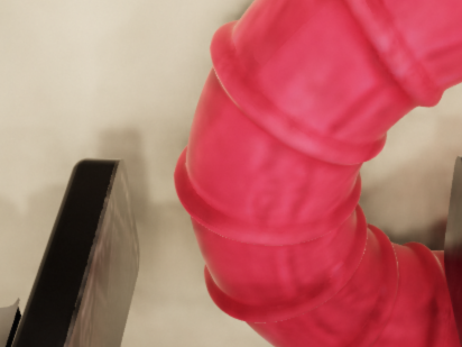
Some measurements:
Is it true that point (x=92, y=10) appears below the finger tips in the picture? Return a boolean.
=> False
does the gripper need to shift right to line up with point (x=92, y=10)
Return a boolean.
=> False
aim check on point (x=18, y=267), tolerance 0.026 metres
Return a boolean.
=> False
